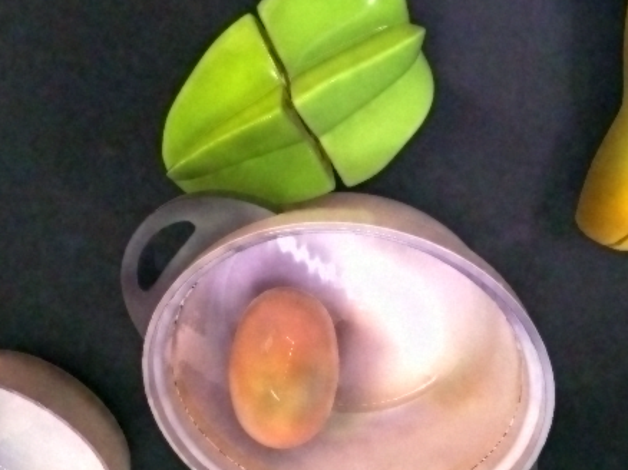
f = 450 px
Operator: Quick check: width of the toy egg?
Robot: 3.9 centimetres
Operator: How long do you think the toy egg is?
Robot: 5.8 centimetres
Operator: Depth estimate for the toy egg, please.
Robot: 14.4 centimetres
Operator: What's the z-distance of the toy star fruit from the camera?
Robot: 10.4 centimetres
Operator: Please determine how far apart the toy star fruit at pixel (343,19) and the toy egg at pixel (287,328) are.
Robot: 8.5 centimetres
